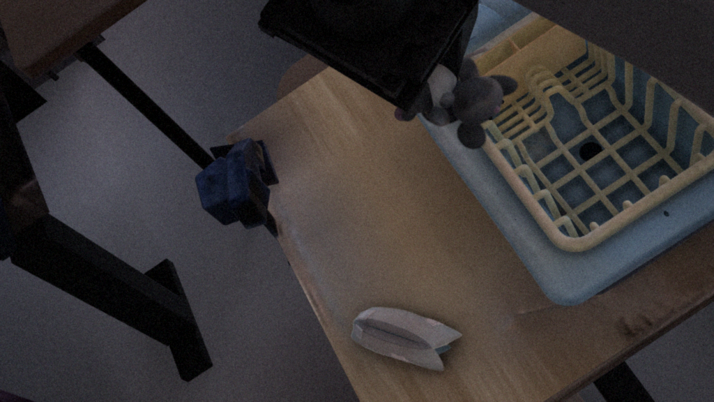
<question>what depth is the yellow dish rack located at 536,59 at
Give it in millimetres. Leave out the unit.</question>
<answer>620</answer>
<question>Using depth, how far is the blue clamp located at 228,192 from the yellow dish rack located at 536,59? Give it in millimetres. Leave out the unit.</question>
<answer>271</answer>
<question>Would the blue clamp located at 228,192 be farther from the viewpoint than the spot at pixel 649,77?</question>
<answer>yep</answer>
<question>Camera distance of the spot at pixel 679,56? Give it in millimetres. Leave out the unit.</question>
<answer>197</answer>
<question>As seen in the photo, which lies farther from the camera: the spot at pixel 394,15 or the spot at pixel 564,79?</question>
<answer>spot at pixel 564,79</answer>
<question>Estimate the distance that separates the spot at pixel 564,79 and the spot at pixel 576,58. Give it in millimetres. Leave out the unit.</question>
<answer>22</answer>
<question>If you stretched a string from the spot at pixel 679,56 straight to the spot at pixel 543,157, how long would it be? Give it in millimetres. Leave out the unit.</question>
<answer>440</answer>
